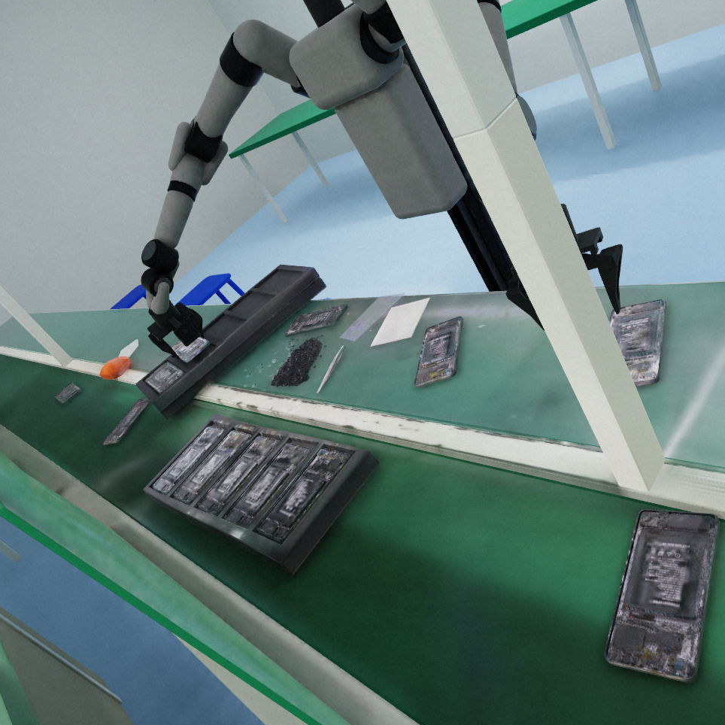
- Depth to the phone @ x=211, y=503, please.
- 41.5 inches
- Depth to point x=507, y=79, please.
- 18.3 inches
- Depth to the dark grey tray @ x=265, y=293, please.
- 64.0 inches
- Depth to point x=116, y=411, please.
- 69.9 inches
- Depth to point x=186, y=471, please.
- 46.9 inches
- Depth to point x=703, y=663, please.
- 20.2 inches
